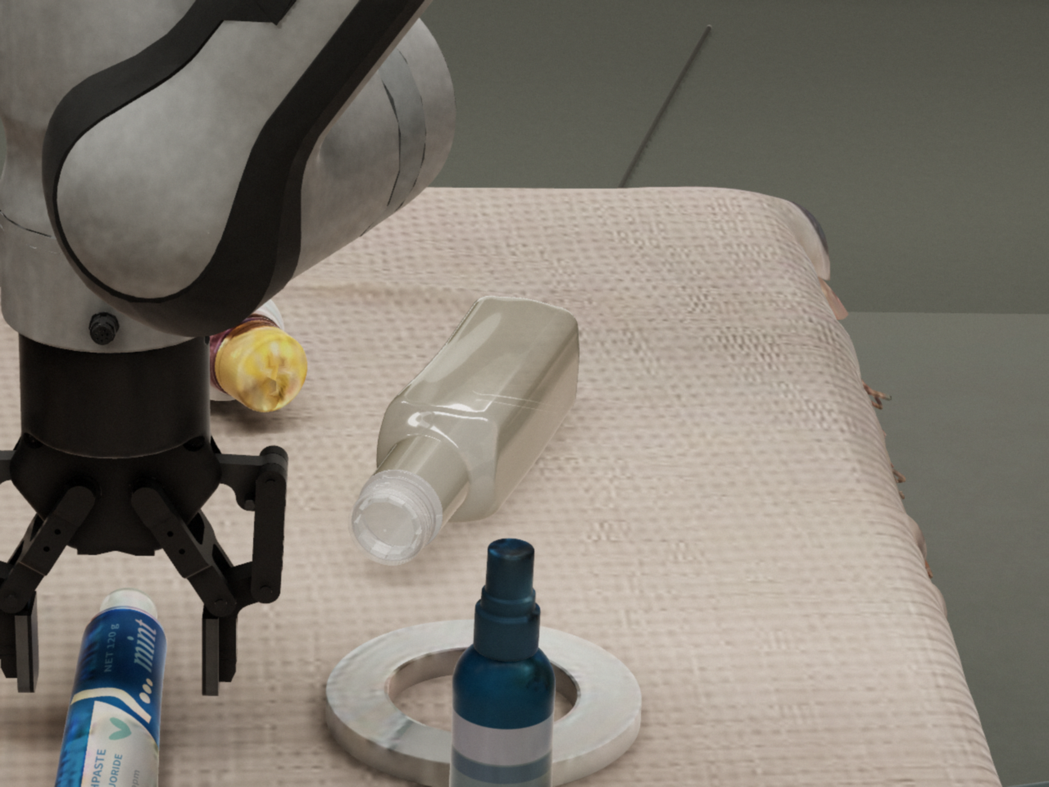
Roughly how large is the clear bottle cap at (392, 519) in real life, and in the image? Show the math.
True size: about 3.8 cm
Opposite edges: (366, 557), (413, 491)
Size in the image = sqrt((413 - 366)^2 + (557 - 491)^2) = 81 px
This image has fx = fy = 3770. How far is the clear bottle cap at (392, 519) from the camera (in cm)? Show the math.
Distance = focal length * true size / size in the image = 3770 * 3.8 / 81 = 176.9 cm
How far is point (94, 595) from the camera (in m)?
1.683
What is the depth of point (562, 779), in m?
1.544
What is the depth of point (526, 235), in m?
2.092
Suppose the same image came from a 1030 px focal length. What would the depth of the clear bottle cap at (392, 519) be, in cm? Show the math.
Distance = focal length * true size / size in the image = 1030 * 3.8 / 81 = 48.3 cm
